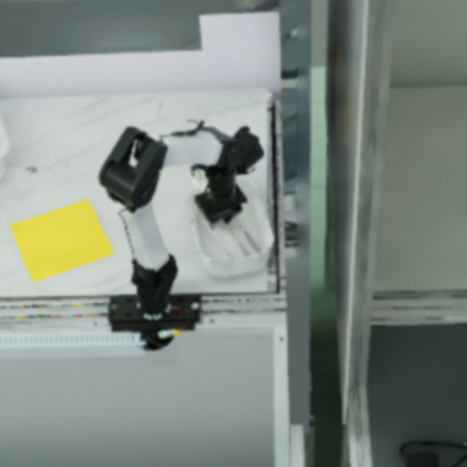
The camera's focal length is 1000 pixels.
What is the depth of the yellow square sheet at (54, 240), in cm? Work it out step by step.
True size ≈ 19.6 cm
Opposite edges: (20, 253), (100, 225)
Apparent size = √((100 − 20)² + (253 − 225)²) = 85 px
Distance = focal length × true size ÷ apparent size = 1000 × 19.6 ÷ 85 = 230.6 cm
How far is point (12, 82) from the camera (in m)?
2.68
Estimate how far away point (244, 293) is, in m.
2.19
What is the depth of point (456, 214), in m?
2.29
